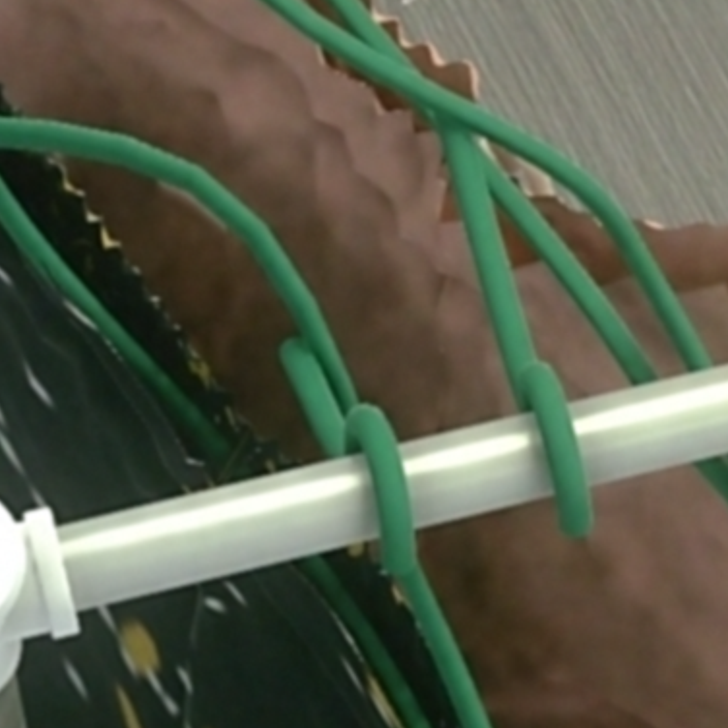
Please give distance of the green clothes hanger located at x=475, y=179 from the spot at x=614, y=639.
A: 18.4 inches B: 9.0 inches C: 12.9 inches D: 6.3 inches
Answer:
D
Give me the range from the camera to the green clothes hanger located at x=475, y=179.
A: 43.4 inches B: 94.8 inches
Answer:
A
Can you tell how far the spot at x=413, y=246 is from the camera?
A: 47.2 inches B: 21.8 inches C: 102.0 inches
Answer:
A
